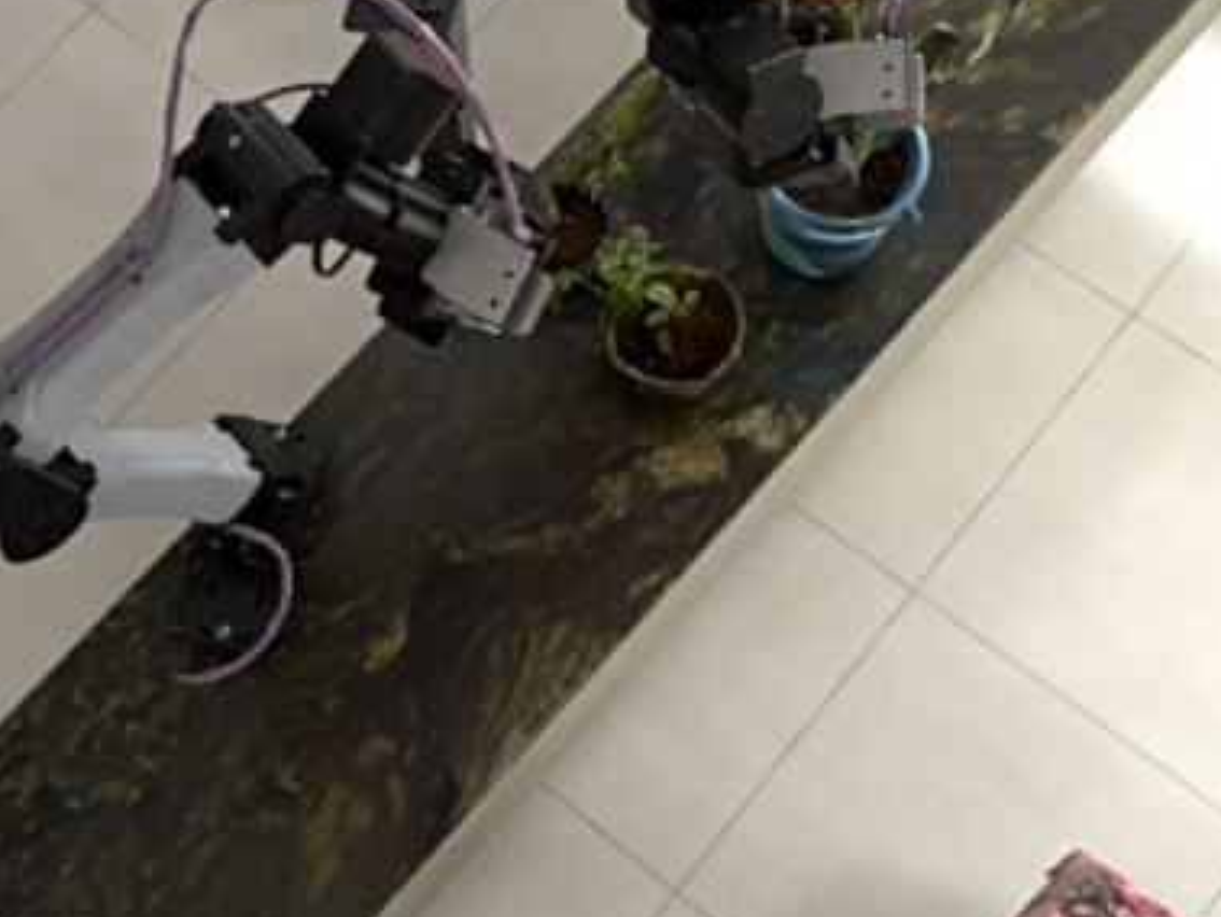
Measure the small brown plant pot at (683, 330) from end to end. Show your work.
True span ~ 11.9 cm
Edges: (597, 314), (742, 314)
Span in pixels = 742 - 597 = 145 px
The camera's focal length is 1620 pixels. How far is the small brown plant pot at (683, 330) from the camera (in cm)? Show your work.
Depth = focal length * true span / span in pixels = 1620 * 11.9 / 145 = 133.0 cm
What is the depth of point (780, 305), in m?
1.40
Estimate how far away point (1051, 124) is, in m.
1.43
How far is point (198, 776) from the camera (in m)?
1.32
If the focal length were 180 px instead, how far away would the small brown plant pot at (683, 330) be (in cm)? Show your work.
Depth = focal length * true span / span in pixels = 180 * 11.9 / 145 = 14.8 cm
